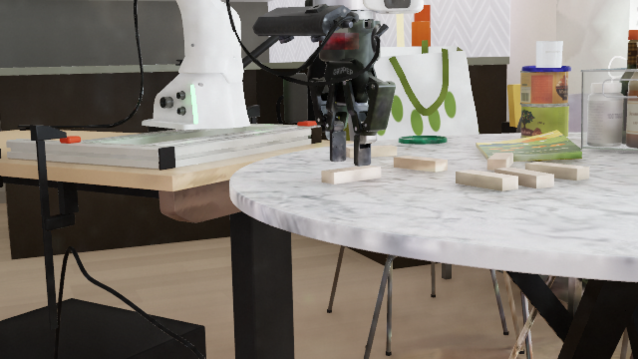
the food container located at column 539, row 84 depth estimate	1.40m.
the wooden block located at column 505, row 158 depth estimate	1.04m.
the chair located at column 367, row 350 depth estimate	2.06m.
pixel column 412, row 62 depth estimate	2.52m.
